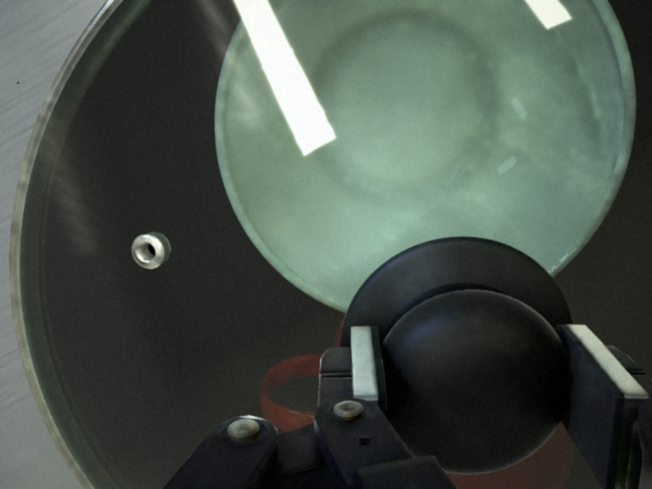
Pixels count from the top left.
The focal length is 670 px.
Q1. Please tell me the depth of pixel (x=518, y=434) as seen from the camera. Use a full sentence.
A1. Seen from the camera, pixel (x=518, y=434) lies at a depth of 14.9 cm.

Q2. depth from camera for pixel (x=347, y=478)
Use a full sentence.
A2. The depth at pixel (x=347, y=478) is 10.3 cm.

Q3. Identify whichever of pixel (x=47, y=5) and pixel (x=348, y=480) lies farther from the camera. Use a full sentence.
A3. Out of pixel (x=47, y=5) and pixel (x=348, y=480), the one further from the camera is pixel (x=47, y=5).

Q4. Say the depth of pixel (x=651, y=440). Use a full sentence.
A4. The depth at pixel (x=651, y=440) is 11.1 cm.

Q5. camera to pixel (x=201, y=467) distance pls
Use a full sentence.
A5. The range from the camera to pixel (x=201, y=467) is 10.6 cm.

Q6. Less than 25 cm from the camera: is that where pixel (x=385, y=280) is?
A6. yep

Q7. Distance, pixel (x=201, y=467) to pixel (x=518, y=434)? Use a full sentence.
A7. Between pixel (x=201, y=467) and pixel (x=518, y=434), the distance is 7.6 cm.

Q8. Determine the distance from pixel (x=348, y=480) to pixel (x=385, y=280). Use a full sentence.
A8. The distance of pixel (x=348, y=480) from pixel (x=385, y=280) is about 7.0 cm.

